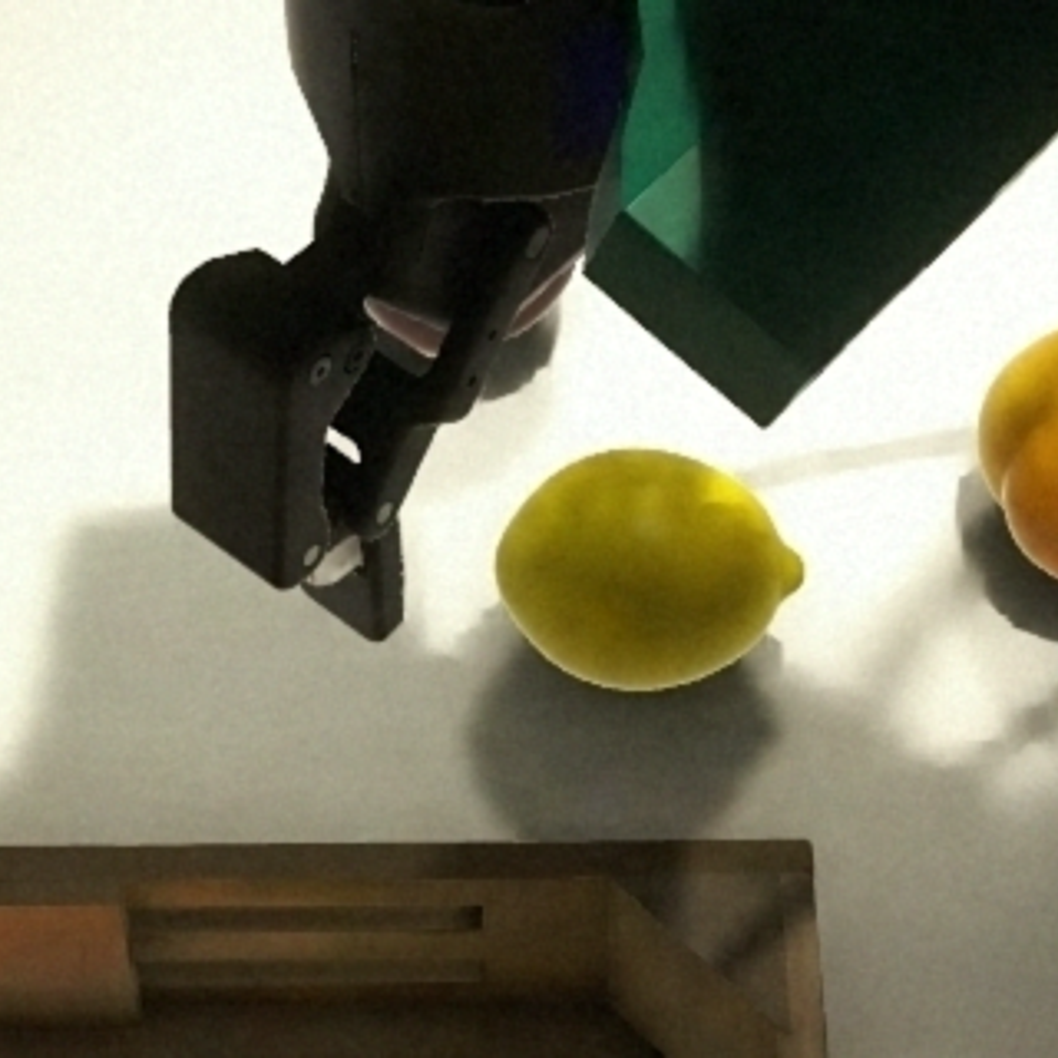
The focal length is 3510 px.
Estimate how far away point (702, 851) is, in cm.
67.5
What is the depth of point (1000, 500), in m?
0.767
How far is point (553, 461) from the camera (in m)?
0.802
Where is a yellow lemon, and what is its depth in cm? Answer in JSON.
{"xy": [695, 567], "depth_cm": 72.4}
